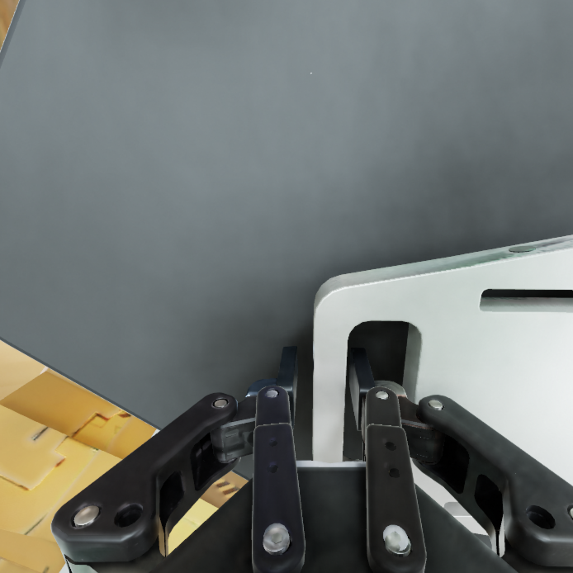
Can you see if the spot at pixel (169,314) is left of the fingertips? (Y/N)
Y
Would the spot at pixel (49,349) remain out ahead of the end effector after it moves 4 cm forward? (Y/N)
N
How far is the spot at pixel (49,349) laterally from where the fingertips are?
left by 15.5 cm
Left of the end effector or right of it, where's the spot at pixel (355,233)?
right
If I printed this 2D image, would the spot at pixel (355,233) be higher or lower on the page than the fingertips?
higher
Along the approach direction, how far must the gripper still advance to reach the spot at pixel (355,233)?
around 1.8 cm
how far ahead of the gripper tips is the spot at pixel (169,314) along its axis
around 1.8 cm
